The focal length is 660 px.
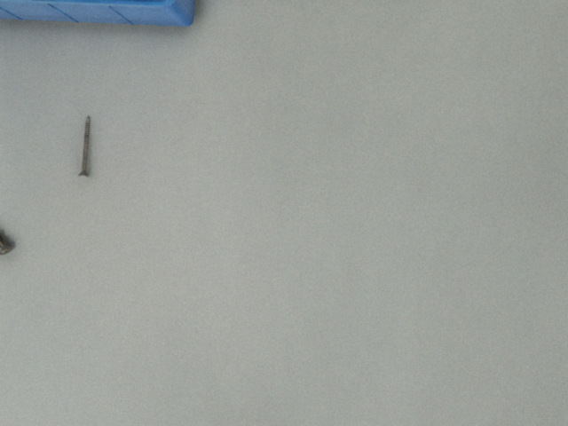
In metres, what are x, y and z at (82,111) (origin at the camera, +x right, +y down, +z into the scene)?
(-0.100, -0.050, 0.327)

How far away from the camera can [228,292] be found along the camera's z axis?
0.323m

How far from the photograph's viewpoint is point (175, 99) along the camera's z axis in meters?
0.323

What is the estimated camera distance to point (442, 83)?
1.028 ft

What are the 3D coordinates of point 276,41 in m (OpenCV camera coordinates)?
(-0.004, -0.083, 0.319)

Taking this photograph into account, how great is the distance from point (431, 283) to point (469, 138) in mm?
71

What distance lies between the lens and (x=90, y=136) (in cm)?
32.7

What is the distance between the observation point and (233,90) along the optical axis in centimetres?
32.1

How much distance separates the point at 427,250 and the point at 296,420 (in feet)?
0.342

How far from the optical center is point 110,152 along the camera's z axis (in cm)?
32.6

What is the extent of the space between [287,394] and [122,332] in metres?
0.087

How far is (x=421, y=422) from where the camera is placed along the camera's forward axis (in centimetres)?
31.8

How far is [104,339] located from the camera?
12.94 inches

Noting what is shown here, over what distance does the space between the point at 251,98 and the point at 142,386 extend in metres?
0.152

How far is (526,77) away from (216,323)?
190mm

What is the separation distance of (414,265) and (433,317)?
0.086 feet

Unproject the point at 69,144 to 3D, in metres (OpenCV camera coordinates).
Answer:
(-0.107, -0.034, 0.327)

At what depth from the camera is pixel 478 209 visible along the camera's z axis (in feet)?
1.029
